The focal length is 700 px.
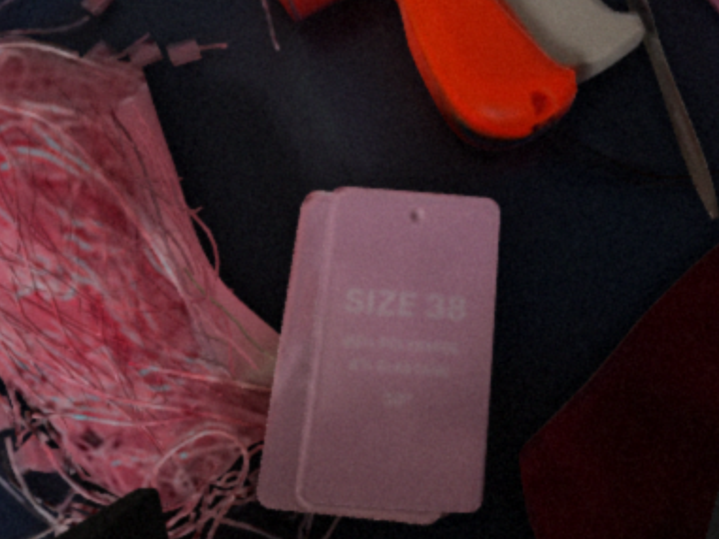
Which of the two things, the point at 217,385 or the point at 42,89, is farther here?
the point at 42,89

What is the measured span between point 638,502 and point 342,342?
0.306 feet

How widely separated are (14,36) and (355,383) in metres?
0.172

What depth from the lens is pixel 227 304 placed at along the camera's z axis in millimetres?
220

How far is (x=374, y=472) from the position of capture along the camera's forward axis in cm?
17.8

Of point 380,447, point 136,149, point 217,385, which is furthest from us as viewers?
point 136,149

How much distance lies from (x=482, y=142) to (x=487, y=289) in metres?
0.061

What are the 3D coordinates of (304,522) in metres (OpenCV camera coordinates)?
(-0.016, 0.074, 0.204)

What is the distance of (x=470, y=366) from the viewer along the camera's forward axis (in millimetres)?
183

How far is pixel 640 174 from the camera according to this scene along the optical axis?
22.5 centimetres

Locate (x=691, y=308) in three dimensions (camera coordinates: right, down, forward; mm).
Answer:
(100, 11, 198)

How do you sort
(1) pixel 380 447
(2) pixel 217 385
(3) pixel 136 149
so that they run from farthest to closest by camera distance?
1. (3) pixel 136 149
2. (2) pixel 217 385
3. (1) pixel 380 447

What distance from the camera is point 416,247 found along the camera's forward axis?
19.3 centimetres

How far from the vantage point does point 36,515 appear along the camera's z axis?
21.0 centimetres

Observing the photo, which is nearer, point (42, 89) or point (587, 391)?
point (587, 391)

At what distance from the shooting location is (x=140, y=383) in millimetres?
201

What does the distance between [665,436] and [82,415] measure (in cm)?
16.1

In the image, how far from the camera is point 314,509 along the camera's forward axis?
179mm

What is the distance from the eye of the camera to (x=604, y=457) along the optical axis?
0.189 meters

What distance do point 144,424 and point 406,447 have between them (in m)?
0.071

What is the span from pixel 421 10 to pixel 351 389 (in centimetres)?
12.4

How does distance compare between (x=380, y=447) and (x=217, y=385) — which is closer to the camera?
(x=380, y=447)

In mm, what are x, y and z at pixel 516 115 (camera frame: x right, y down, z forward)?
(49, -47, 214)
